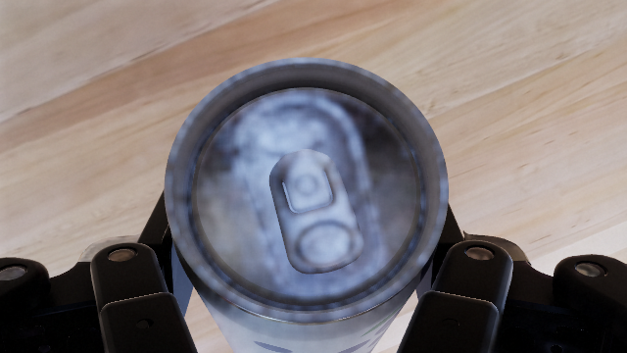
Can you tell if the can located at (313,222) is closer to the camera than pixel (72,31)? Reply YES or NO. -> YES.
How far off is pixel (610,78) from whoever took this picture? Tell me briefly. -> Roughly 0.386 m.
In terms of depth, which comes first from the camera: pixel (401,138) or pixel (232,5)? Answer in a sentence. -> Pixel (401,138) is closer.
